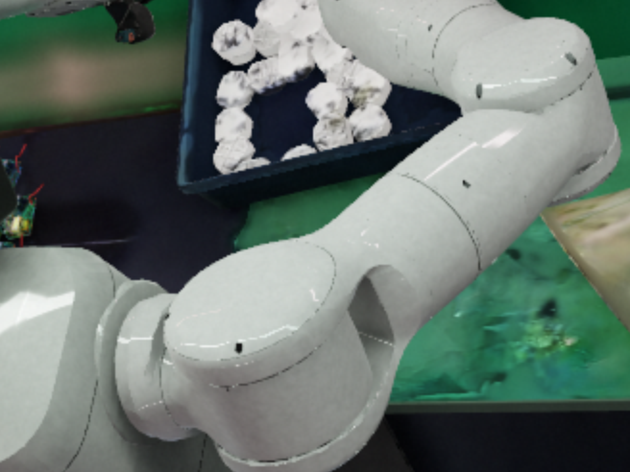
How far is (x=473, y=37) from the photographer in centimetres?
114.8

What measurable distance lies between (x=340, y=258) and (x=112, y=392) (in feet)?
0.563

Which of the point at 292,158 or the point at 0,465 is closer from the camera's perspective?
the point at 0,465

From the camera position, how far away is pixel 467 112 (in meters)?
1.086

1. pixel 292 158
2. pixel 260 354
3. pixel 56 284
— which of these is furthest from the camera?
pixel 292 158

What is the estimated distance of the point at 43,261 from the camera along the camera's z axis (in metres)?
0.988

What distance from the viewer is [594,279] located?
1309 millimetres

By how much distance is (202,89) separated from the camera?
1.758m

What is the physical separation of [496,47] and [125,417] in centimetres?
37.0

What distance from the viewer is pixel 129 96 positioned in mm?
1887

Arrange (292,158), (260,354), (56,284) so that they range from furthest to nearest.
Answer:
(292,158) > (56,284) > (260,354)

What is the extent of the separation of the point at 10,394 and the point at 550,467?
1412 millimetres

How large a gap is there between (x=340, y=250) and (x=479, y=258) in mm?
103

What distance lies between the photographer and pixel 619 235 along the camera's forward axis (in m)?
1.329

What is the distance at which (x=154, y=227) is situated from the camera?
177.4 cm

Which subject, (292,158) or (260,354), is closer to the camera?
(260,354)

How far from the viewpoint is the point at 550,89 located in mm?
1046

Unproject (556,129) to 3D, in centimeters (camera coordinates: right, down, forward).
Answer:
(16.3, -7.2, 104.4)

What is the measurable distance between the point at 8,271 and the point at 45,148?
0.941 metres

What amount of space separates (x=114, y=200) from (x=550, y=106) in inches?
34.20

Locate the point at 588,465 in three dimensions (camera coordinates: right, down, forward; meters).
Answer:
(0.390, 0.327, 2.209)

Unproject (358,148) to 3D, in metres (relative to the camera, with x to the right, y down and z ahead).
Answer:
(0.045, -0.091, 1.584)
